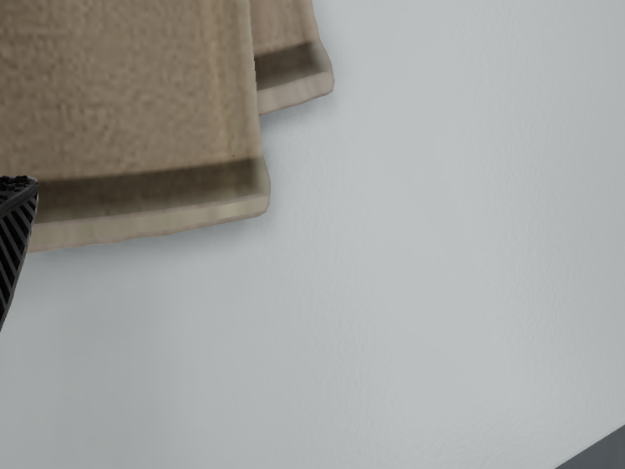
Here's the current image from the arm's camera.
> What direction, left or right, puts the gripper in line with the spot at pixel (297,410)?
Right.
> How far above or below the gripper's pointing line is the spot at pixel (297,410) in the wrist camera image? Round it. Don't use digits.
Down by twelve centimetres.
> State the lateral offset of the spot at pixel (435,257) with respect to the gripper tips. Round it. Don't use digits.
Right by eight centimetres.
